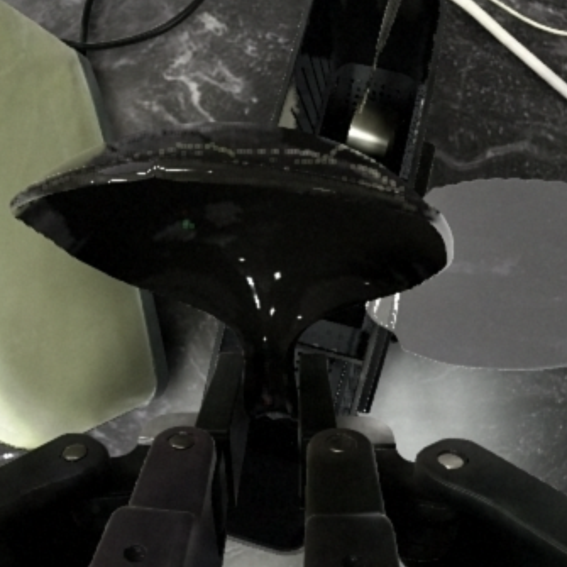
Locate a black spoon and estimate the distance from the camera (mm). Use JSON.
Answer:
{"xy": [288, 227], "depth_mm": 88}

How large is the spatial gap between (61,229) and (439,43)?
0.18m

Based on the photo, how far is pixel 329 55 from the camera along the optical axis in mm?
249

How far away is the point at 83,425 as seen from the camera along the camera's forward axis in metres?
0.21

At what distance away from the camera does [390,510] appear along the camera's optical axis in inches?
2.97

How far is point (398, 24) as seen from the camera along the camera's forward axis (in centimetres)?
21.8

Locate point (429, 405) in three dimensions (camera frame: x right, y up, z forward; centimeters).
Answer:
(9.1, -7.7, 28.9)

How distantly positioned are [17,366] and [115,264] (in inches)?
4.76

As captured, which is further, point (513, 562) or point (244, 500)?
point (244, 500)

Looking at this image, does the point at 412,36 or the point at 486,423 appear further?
the point at 486,423

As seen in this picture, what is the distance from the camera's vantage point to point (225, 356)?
0.397 ft

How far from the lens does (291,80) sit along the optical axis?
0.19m

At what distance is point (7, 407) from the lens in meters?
0.16

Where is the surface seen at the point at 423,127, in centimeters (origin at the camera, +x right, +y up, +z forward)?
(5.5, 6.1, 17.8)

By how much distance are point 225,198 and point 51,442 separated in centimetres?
5.5

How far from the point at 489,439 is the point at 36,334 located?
0.881 ft

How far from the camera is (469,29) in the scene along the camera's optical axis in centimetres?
28.0

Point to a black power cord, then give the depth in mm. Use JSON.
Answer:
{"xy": [73, 44], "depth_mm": 300}

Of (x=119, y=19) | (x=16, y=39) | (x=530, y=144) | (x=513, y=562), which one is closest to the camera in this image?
(x=513, y=562)

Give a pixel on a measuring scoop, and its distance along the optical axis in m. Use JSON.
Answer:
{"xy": [368, 117], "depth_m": 0.239}
